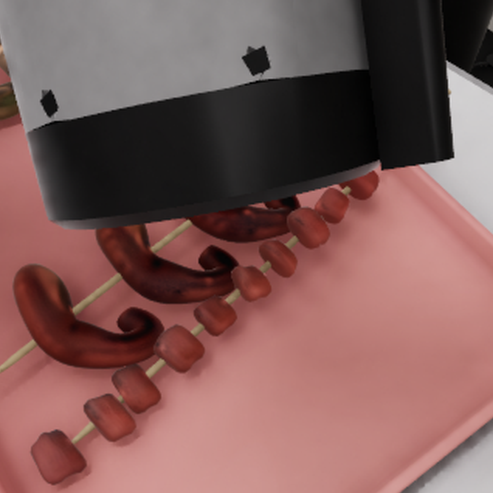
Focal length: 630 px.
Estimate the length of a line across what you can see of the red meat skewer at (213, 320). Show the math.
Actual size ≈ 17.4 cm
Edges: (40, 474), (378, 176)
Size in pixels = √((378 - 40)² + (474 - 176)²) = 451 px
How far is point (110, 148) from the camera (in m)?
0.09
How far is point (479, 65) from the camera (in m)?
0.85
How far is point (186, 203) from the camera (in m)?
0.09
